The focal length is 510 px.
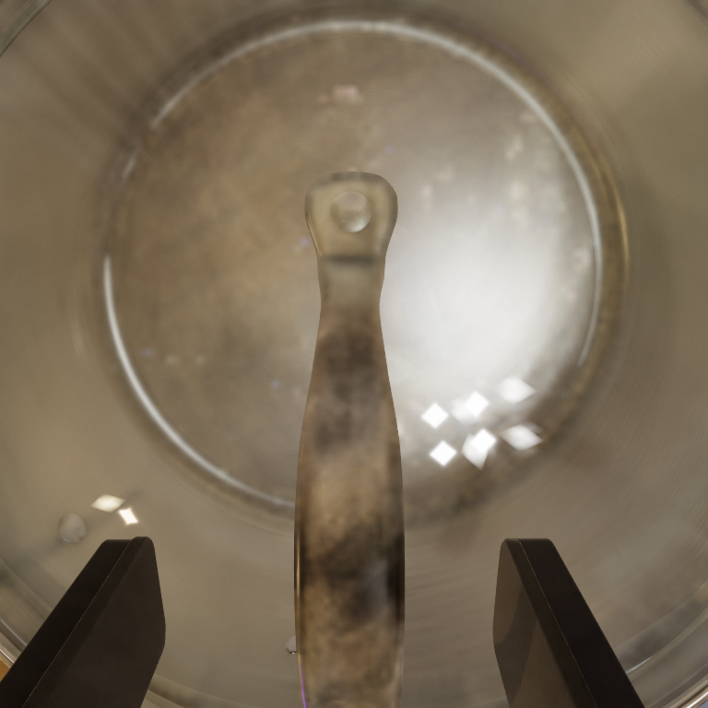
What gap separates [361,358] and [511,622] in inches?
1.71

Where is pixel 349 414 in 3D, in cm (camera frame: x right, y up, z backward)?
(-0.1, -0.8, -6.4)

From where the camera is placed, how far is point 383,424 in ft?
0.21

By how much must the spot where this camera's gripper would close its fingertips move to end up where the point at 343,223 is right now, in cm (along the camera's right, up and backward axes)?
(0.2, 5.8, -0.3)

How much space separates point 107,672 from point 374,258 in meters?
0.07

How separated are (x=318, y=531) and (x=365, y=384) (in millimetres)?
19

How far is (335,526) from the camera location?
0.06 metres

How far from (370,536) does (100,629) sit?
0.112 feet

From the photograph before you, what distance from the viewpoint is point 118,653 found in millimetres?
65

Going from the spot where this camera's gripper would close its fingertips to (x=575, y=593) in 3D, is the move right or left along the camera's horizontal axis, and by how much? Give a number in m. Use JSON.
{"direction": "right", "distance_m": 0.032}

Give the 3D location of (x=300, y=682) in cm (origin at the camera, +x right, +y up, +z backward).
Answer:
(-0.7, -4.4, -6.8)

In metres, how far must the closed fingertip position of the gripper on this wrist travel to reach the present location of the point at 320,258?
0.05

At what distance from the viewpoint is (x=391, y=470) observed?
6.2 centimetres

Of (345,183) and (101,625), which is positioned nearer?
(101,625)

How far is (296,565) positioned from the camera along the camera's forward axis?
2.49 inches

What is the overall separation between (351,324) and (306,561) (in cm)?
3.2

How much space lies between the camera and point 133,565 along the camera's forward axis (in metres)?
0.07

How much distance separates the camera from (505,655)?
0.07m

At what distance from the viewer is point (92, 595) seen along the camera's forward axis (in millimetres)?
65

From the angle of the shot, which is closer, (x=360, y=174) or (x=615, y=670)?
(x=615, y=670)

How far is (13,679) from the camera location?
0.175 ft

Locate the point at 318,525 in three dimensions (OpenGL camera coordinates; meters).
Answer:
(-0.004, -0.021, -0.061)

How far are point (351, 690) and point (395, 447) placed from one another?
0.03m
